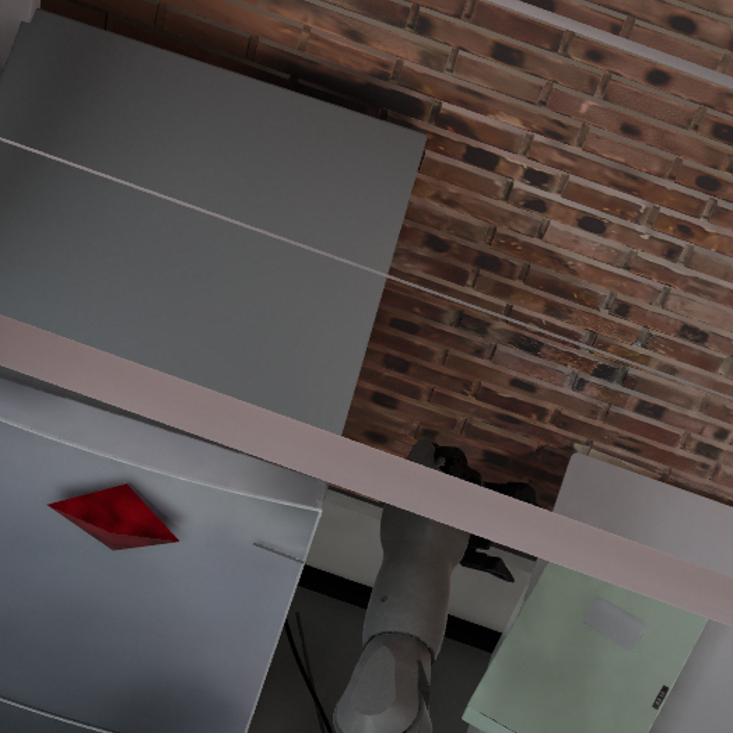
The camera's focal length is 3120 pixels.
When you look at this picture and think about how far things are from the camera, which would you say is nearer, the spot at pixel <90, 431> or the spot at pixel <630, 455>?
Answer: spot at pixel <90, 431>
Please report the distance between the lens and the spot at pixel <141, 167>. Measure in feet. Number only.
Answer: 12.6
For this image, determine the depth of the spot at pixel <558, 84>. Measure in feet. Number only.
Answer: 12.7
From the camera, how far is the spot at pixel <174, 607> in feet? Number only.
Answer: 13.0
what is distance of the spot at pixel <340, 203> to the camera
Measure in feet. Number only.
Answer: 12.7
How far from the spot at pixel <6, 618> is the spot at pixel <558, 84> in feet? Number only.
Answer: 3.3
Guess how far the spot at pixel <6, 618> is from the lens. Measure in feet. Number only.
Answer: 13.5
